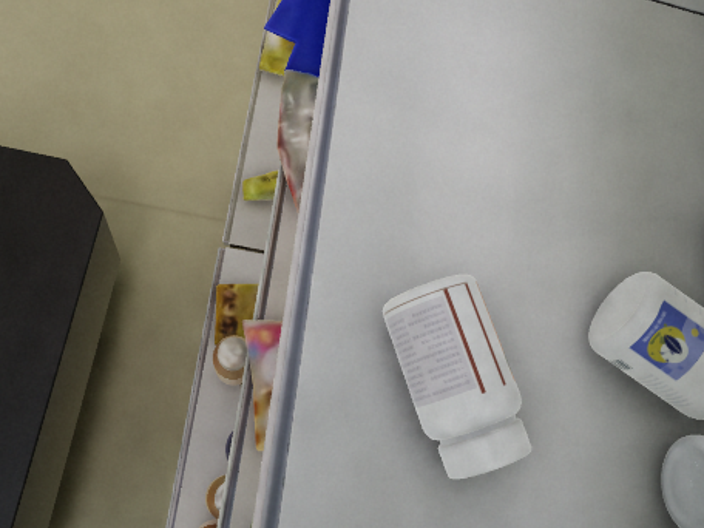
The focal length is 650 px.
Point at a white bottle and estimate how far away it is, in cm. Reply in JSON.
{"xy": [442, 358], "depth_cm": 28.0}
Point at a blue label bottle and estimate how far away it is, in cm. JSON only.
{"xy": [697, 354], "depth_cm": 30.7}
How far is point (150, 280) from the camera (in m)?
1.071
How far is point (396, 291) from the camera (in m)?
0.332
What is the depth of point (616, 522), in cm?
32.1
